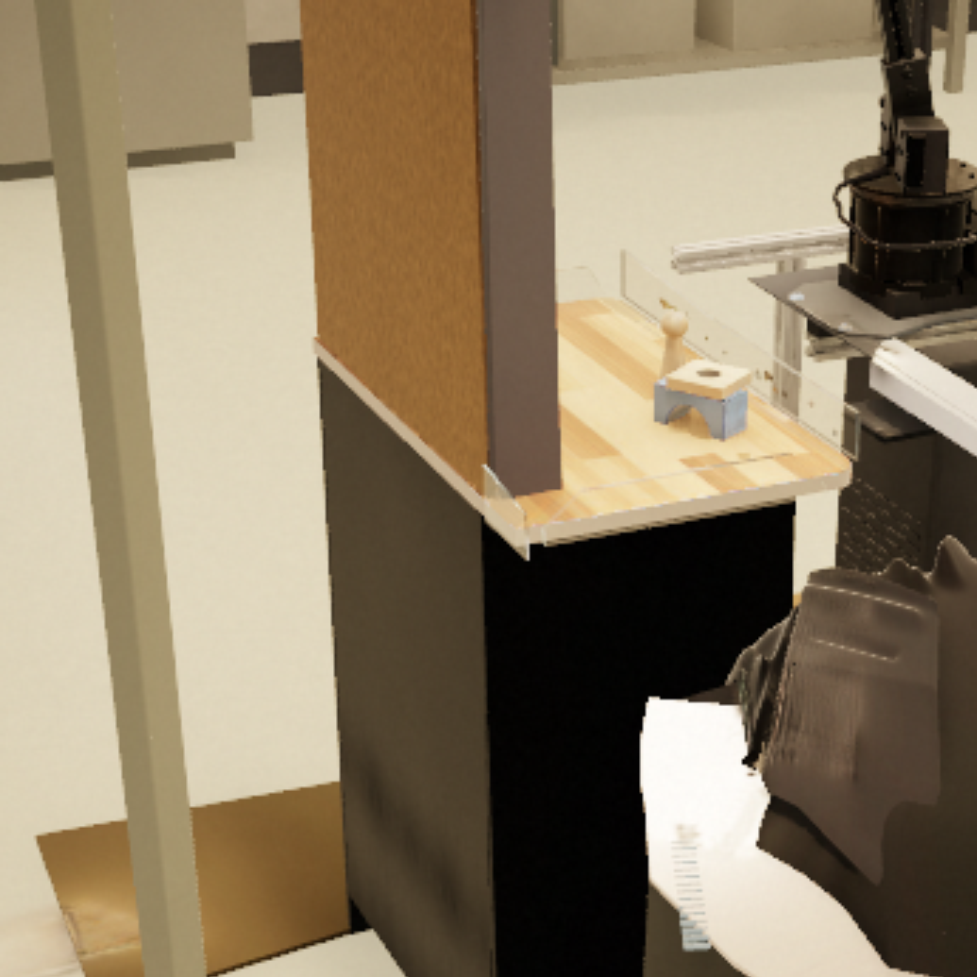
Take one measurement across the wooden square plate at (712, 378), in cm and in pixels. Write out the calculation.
Real span ≈ 5.1 cm
Edges: (674, 371), (744, 387)
Span in the image = √((744 − 674)² + (387 − 371)²) = 72 px
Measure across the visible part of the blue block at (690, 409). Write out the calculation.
Real span ≈ 6.6 cm
Edges: (654, 406), (747, 416)
Span in the image = √((747 − 654)² + (416 − 406)²) = 94 px
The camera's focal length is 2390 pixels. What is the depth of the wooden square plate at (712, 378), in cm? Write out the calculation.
Distance from the camera = focal length × real span / span in the image = 2390 × 5.1 / 72 = 169.3 cm
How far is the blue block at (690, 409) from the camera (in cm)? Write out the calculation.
Distance from the camera = focal length × real span / span in the image = 2390 × 6.6 / 94 = 167.8 cm
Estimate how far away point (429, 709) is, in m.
1.75
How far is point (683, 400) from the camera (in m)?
1.65
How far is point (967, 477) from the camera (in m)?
2.05
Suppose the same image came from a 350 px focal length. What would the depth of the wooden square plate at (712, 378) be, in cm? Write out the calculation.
Distance from the camera = focal length × real span / span in the image = 350 × 5.1 / 72 = 24.8 cm
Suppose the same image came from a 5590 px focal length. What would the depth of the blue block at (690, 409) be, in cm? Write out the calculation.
Distance from the camera = focal length × real span / span in the image = 5590 × 6.6 / 94 = 392.5 cm
